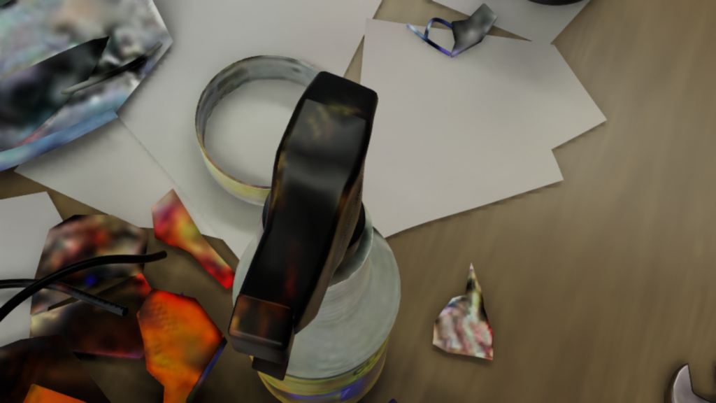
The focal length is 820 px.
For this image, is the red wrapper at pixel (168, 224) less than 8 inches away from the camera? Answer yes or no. No.
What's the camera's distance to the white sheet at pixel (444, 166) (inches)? 19.0
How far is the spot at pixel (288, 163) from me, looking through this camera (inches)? 8.4
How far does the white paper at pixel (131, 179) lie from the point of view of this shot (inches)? 18.4
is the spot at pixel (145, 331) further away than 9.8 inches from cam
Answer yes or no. Yes.
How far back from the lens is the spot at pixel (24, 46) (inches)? 18.5
